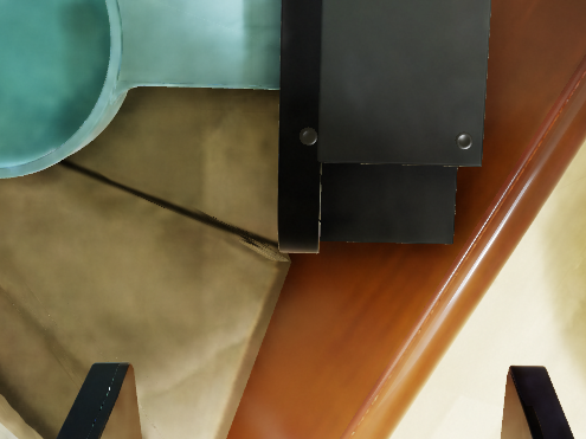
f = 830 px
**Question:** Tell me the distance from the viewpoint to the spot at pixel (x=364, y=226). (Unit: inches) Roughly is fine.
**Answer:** ~9 in.

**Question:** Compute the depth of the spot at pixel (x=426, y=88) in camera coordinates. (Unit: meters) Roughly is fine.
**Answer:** ~0.18 m.

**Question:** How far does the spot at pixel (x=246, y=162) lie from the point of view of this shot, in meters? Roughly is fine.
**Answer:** ~0.23 m.

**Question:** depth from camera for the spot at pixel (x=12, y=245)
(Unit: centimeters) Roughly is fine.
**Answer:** ~25 cm.

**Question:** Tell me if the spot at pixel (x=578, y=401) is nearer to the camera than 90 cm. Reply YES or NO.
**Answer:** YES.

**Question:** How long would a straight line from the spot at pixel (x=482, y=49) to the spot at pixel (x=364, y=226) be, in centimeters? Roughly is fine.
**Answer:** ~6 cm.

